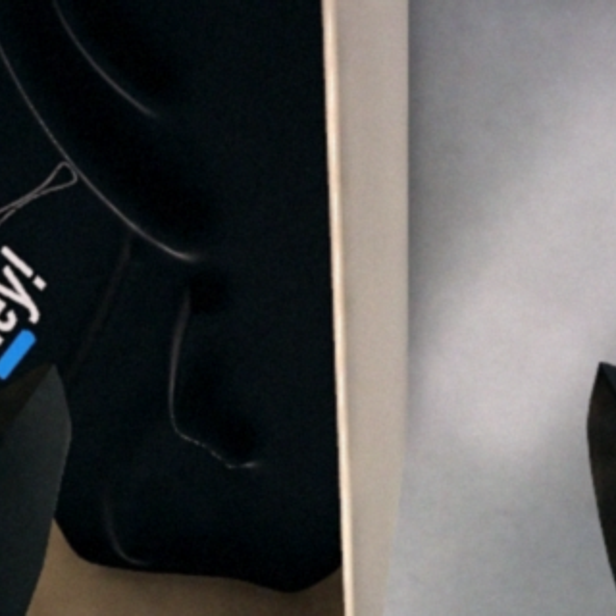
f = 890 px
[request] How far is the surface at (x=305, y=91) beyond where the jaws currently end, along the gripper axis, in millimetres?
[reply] 216 millimetres
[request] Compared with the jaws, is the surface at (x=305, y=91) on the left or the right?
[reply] left
